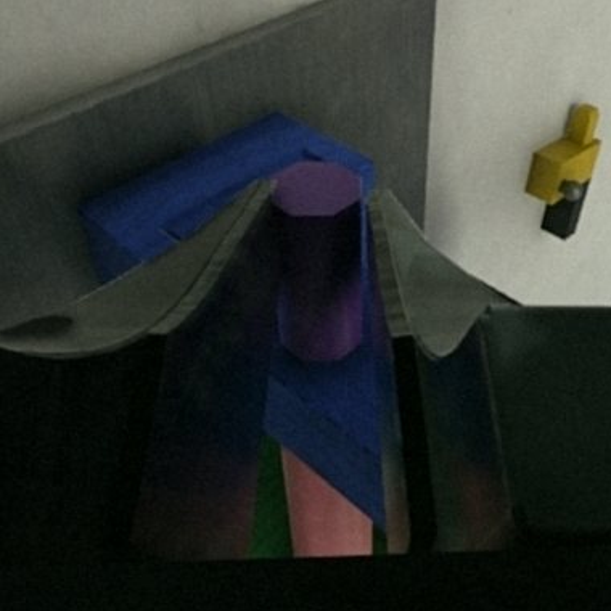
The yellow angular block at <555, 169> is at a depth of 34 centimeters.
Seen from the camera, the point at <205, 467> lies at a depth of 9 centimeters.
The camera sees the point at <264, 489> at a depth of 26 centimeters.
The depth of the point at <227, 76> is 18 centimeters.
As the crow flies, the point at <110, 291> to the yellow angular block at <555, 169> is 29 centimeters.
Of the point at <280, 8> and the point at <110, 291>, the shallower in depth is the point at <110, 291>.
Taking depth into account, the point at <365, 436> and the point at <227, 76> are 9 centimeters apart.
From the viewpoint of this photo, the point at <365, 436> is 15 centimeters away.
